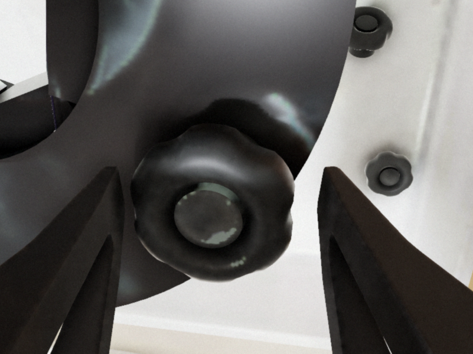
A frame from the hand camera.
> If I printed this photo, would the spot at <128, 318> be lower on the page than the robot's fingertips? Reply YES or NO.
YES.
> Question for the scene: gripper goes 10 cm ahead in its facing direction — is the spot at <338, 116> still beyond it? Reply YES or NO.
YES.
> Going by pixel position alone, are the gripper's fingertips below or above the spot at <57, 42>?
Below.
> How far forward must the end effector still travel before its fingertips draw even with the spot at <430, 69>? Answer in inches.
9.5
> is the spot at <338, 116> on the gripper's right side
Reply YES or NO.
YES.
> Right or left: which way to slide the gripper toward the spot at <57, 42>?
left
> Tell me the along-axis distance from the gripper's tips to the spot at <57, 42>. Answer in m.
0.028
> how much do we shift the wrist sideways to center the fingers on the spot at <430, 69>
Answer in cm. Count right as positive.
15.0
